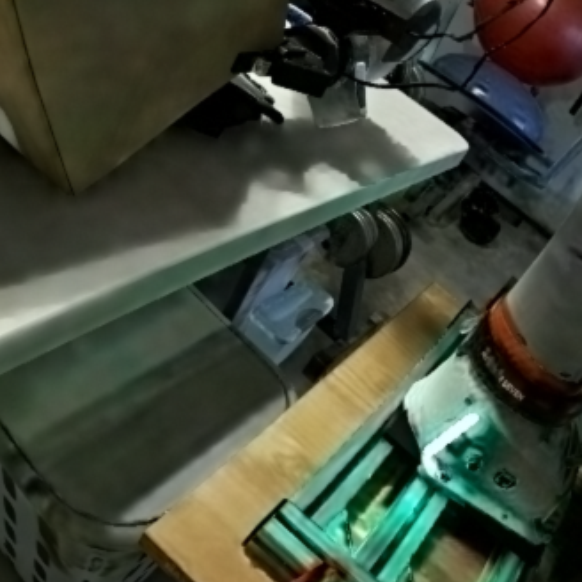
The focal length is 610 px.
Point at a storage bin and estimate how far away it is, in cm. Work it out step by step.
Pixel: (279, 322)
Endpoints: (270, 298), (306, 334)
Span in the image = √((306 − 270)² + (334 − 298)²) = 51 px
True span ≈ 13.3 cm
Depth = focal length × true span / span in the image = 610 × 13.3 / 51 = 159.1 cm
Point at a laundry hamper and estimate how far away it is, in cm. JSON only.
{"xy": [105, 556], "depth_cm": 65.2}
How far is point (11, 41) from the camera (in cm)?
32.9
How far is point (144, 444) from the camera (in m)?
0.641
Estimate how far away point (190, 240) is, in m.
0.509
